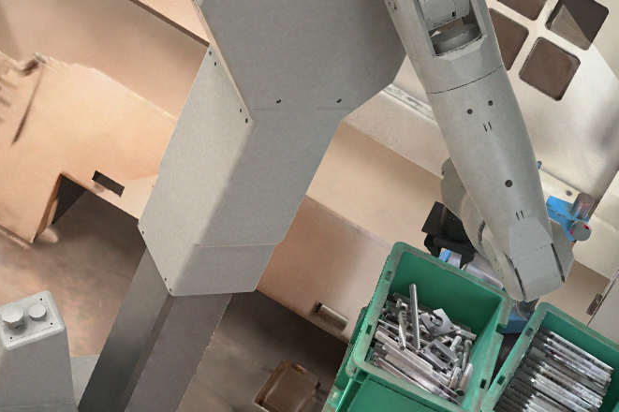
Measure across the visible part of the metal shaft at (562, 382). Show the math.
Physical size ≈ 13.7 cm
Edges: (525, 361), (600, 405)
Size in pixels = √((600 − 525)² + (405 − 361)²) = 87 px
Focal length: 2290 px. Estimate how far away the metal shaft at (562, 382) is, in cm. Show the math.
Distance = focal length × physical size / size in pixels = 2290 × 13.7 / 87 = 360.6 cm
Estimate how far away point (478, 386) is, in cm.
350.9
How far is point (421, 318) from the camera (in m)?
3.663
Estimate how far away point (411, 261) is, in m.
3.688
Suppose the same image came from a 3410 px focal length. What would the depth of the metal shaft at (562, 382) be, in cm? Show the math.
Distance = focal length × physical size / size in pixels = 3410 × 13.7 / 87 = 537.0 cm
